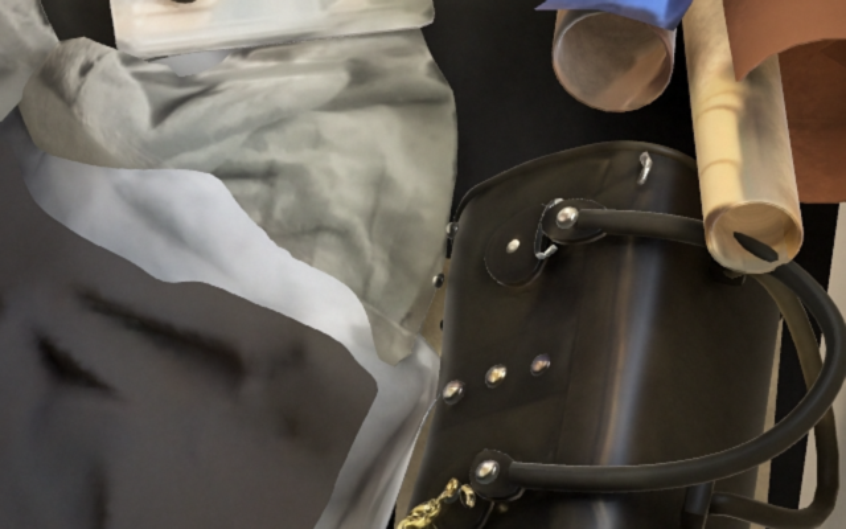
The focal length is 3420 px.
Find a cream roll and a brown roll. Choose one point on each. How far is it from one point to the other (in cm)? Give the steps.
Cream roll: pixel (748, 109), depth ≈ 173.9 cm
Brown roll: pixel (588, 53), depth ≈ 181.8 cm
Difference across the image ≈ 8.4 cm
Depth difference = 181.8 - 173.9 = 7.9 cm
Distance = √(difference across the image² + depth difference²) = √(8.4² + 7.9²) = 11.5 cm
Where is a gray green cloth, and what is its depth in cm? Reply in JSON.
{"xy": [331, 187], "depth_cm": 192.9}
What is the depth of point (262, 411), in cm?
185.4
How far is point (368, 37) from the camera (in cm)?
199.6
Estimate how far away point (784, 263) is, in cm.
170.6
